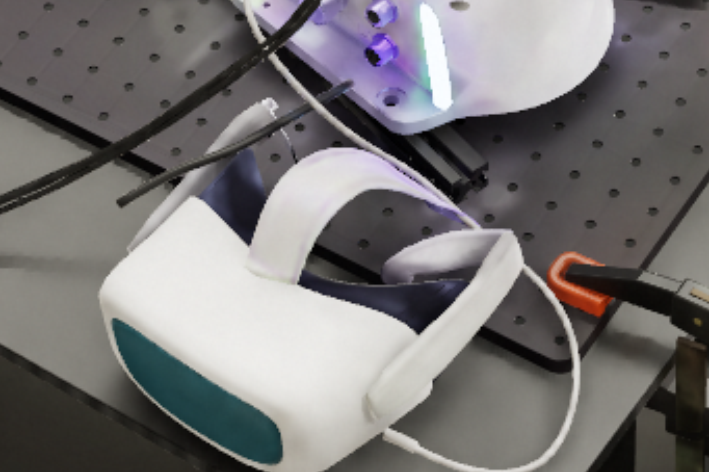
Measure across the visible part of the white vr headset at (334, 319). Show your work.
Physical span ~ 18.0 cm
Edges: (171, 193), (430, 393)
Span in the image = sqrt((430 - 171)**2 + (393 - 193)**2) = 327 px
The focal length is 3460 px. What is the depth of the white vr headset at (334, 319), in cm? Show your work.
Depth = focal length * physical span / span in the image = 3460 * 18.0 / 327 = 190.5 cm
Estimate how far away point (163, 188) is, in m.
1.965
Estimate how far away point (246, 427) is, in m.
1.792
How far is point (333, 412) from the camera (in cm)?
177.9
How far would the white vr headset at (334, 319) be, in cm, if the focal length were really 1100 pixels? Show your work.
Depth = focal length * physical span / span in the image = 1100 * 18.0 / 327 = 60.6 cm
